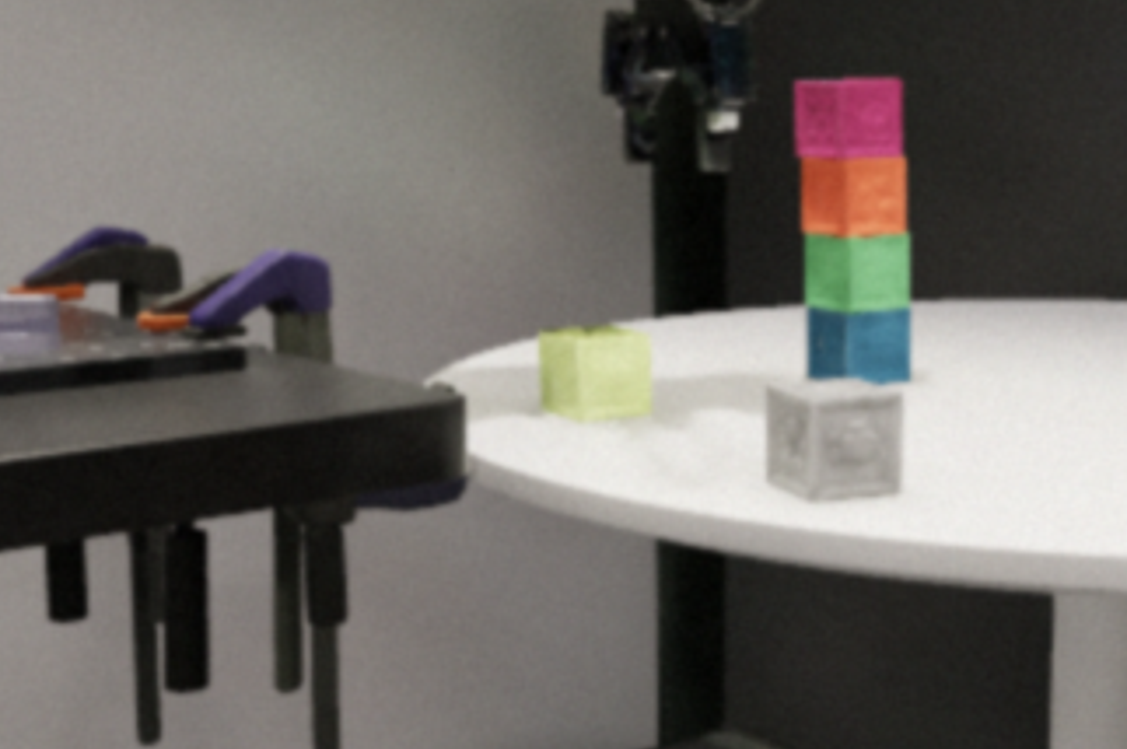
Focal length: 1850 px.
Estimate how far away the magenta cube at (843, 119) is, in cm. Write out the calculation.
Actual size ≈ 7.6 cm
Edge pixels: (794, 119), (903, 119)
Apparent size = 903 − 794 = 109 px
Distance from the camera = focal length × actual size ÷ apparent size = 1850 × 7.6 ÷ 109 = 129.0 cm
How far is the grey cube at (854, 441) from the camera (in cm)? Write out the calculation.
Actual size ≈ 7.4 cm
Edge pixels: (766, 441), (903, 441)
Apparent size = 903 − 766 = 137 px
Distance from the camera = focal length × actual size ÷ apparent size = 1850 × 7.4 ÷ 137 = 99.9 cm
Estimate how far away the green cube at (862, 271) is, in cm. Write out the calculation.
Actual size ≈ 7.4 cm
Edge pixels: (805, 271), (910, 271)
Apparent size = 910 − 805 = 105 px
Distance from the camera = focal length × actual size ÷ apparent size = 1850 × 7.4 ÷ 105 = 130.4 cm
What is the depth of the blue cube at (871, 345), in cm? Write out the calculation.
Actual size ≈ 7.6 cm
Edge pixels: (805, 343), (909, 347)
Apparent size = √((909 − 805)² + (347 − 343)²) = 104 px
Distance from the camera = focal length × actual size ÷ apparent size = 1850 × 7.6 ÷ 104 = 135.2 cm
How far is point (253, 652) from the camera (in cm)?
221.8
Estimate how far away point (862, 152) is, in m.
1.279
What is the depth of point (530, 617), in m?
2.482
